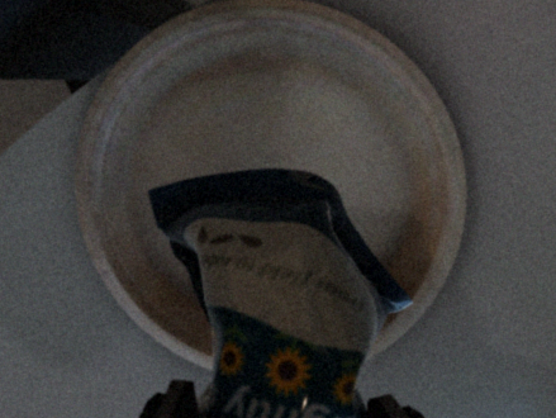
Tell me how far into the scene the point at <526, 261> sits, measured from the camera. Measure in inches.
Around 9.4 in.
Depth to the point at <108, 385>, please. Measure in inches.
It's about 12.2 in away.
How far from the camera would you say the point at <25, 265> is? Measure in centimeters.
The camera is 29.4 cm from the point at <25, 265>.
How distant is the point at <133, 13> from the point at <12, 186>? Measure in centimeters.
39.5 cm
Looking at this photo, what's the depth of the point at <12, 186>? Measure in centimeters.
Close to 27.9 cm.
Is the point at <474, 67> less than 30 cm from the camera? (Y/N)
Y
